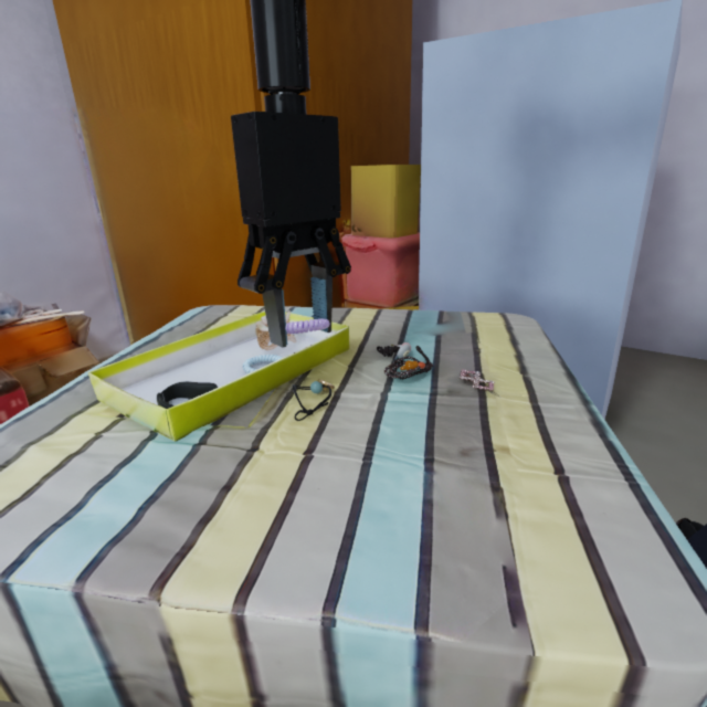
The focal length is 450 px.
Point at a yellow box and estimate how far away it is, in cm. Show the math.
Location: (397, 197)
Opposite edges: (386, 164), (386, 237)
Apparent size = 237 - 164 = 73 px
True size: about 19.3 cm
Depth = focal length * true size / apparent size = 450 * 19.3 / 73 = 119.0 cm
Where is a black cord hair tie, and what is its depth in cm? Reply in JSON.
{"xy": [319, 384], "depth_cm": 50.9}
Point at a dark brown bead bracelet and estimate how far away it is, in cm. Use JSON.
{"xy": [412, 365], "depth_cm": 53.5}
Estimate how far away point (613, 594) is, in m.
0.269
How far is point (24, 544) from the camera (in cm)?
31.5
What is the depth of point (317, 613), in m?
0.261
